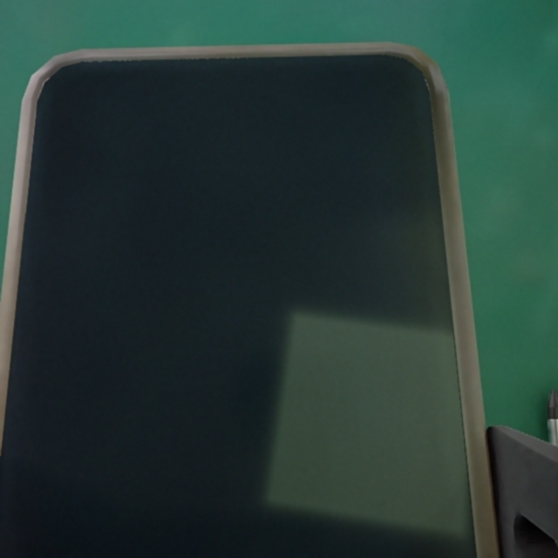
(1) What distance is the spot at pixel [494, 60] from the camera at? Tell me briefly.
Solution: Approximately 23.7cm.
(2) Say which is more distant from the camera: the spot at pixel [234, 44] or the spot at pixel [141, 268]. Tell me briefly.
Solution: My answer is the spot at pixel [234, 44].
(3) The spot at pixel [193, 296] or the spot at pixel [530, 106]: which one is farther away from the camera? Tell me briefly.
Solution: It would be the spot at pixel [530, 106].
(4) Compute the depth of the spot at pixel [291, 91] in camera coordinates. Tell me briefly.
Solution: I'd say 11.2cm.
(5) How far is the spot at pixel [291, 91] located from the spot at pixel [494, 60]? Tell me briefly.
Solution: I'd say 15.7cm.
